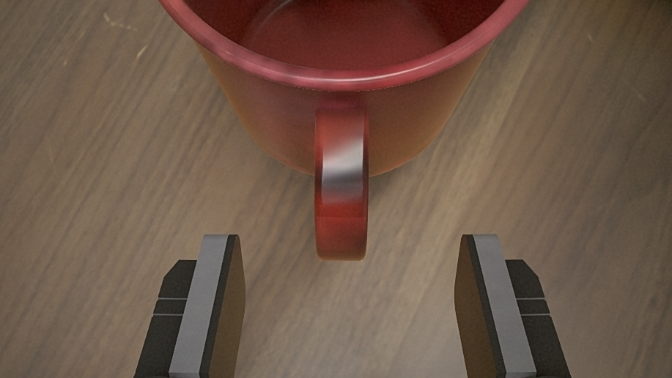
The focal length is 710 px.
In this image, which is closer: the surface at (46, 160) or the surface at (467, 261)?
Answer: the surface at (467, 261)
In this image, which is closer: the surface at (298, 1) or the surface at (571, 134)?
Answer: the surface at (298, 1)
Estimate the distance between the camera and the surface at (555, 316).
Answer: 30.0 cm
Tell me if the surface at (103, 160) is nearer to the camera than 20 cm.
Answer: no
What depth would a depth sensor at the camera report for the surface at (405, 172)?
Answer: 31.9 cm
